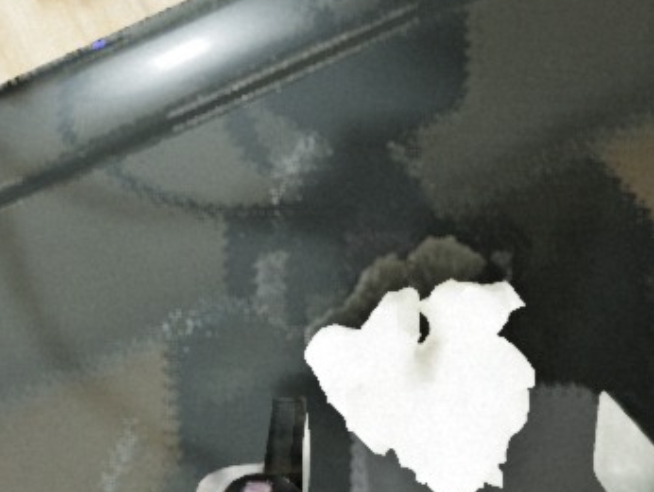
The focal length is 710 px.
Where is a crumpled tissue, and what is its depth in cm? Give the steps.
Location: (363, 371)
Opposite edges: (340, 413), (534, 373)
Apparent size = √((534 - 340)² + (413 - 373)²) = 198 px
True size ≈ 5.1 cm
Distance from the camera = focal length × true size / apparent size = 710 × 5.1 / 198 = 18.3 cm
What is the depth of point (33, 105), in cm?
18.0
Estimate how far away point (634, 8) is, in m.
0.195
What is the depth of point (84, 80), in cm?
18.0
